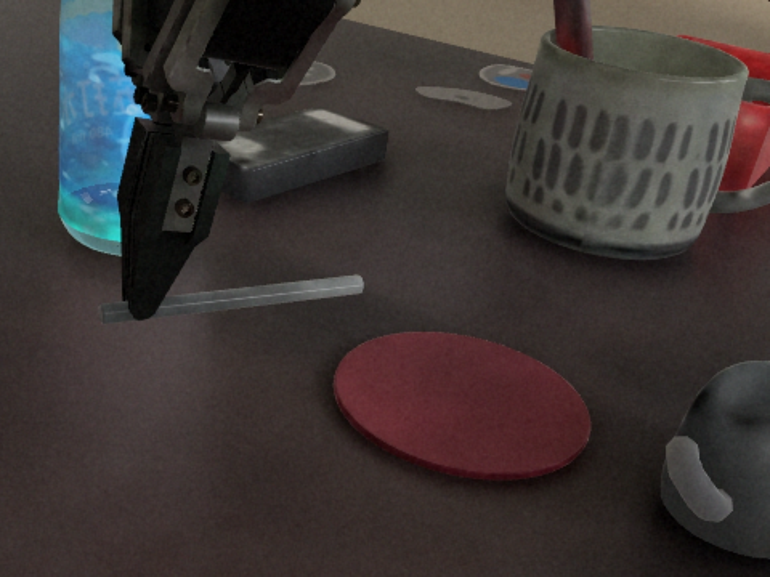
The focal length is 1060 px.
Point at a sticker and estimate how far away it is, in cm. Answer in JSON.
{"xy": [510, 80], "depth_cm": 77.4}
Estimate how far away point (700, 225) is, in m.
0.509
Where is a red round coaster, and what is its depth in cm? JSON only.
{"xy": [453, 428], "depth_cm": 35.7}
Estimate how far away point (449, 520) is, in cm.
32.0
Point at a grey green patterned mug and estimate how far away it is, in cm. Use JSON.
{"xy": [602, 154], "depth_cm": 48.1}
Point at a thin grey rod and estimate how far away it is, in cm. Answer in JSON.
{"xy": [169, 303], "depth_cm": 33.1}
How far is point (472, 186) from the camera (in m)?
0.576
